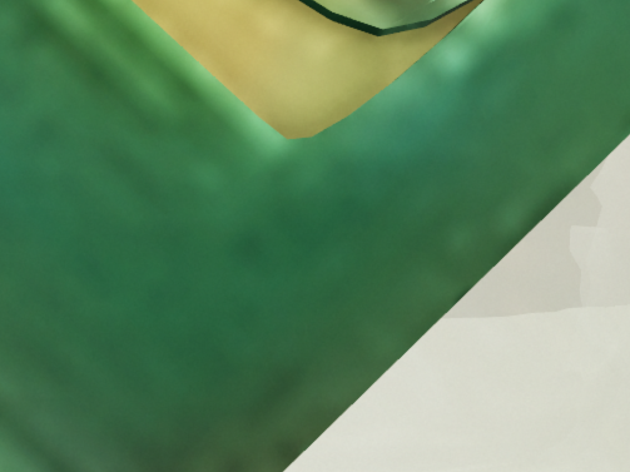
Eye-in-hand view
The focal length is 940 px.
Less than 2 inches from the camera: is that where the spot at <337, 225> is? Return a boolean.
False
Next, the distance between the spot at <431, 107> and the spot at <296, 80>. I need it in inches.
0.5
Distance, the spot at <337, 225> to the spot at <243, 137> in inches?
0.4
Find the depth of the spot at <243, 137>. I need it in inches.
3.2
